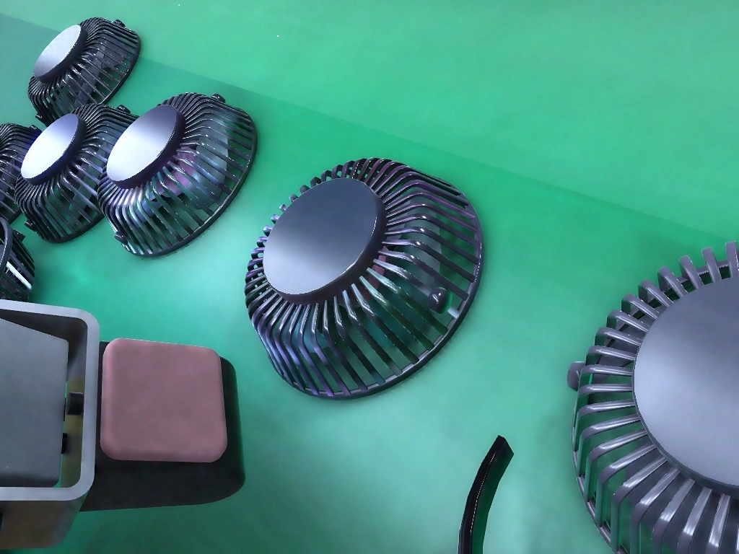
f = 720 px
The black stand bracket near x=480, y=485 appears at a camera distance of two hundred fifty-nine millimetres.
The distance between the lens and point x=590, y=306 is three hundred twenty-seven millimetres.
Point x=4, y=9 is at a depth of one thousand one hundred ninety-six millimetres.
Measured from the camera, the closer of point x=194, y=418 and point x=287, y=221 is point x=194, y=418.
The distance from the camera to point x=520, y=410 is three hundred twenty millimetres.
